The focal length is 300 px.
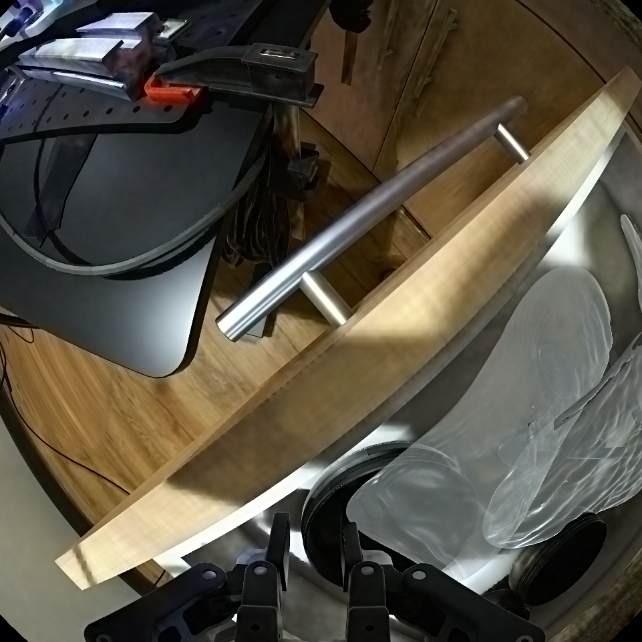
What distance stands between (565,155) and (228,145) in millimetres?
161

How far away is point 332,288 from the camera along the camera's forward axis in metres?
0.108

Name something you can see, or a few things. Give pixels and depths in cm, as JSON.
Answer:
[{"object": "grey cord", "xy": [184, 236], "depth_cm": 12.7}, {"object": "black cylinder", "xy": [549, 561], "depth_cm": 14.6}]

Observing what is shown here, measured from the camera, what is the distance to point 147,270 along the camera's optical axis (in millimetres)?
140

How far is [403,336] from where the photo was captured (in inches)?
2.69

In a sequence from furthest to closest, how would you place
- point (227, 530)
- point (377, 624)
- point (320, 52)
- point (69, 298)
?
point (320, 52)
point (69, 298)
point (227, 530)
point (377, 624)

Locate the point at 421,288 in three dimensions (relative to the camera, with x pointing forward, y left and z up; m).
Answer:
(0.069, -0.024, 0.008)

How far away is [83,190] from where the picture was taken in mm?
139

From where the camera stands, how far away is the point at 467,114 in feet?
1.195

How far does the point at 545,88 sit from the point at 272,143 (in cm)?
35.7

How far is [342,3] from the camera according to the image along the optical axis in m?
0.198

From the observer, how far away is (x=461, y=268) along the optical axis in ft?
0.226

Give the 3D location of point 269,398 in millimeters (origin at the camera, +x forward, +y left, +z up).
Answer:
(68, 12, -18)

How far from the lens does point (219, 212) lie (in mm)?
132

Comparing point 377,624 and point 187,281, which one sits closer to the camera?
point 377,624

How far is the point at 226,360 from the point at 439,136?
80.1 centimetres

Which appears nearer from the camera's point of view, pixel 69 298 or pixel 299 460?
pixel 299 460

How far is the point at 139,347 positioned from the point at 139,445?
99.0 cm
